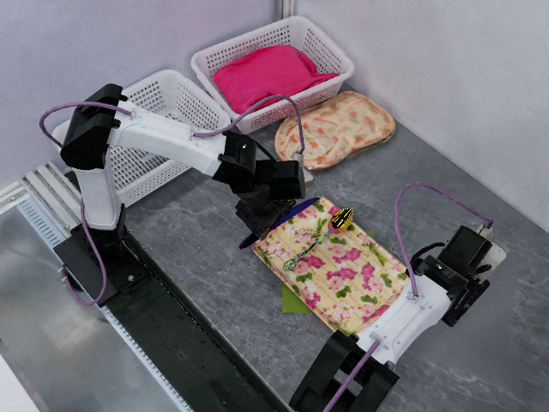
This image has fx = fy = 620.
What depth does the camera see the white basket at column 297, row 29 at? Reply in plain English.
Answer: From the viewpoint of this photo, the white basket at column 297, row 29 is 1.68 m away.
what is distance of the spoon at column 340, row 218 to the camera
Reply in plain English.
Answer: Relative to the camera, the spoon at column 340, row 218 sits at a depth of 1.39 m.
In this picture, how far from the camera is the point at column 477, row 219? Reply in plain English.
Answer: The photo places the point at column 477, row 219 at a depth of 1.42 m.
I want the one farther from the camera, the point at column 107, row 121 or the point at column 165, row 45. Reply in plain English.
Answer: Comparing the point at column 107, row 121 with the point at column 165, row 45, the object at greater depth is the point at column 165, row 45.
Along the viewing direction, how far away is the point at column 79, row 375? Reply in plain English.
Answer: Seen from the camera, the point at column 79, row 375 lies at a depth of 1.19 m.
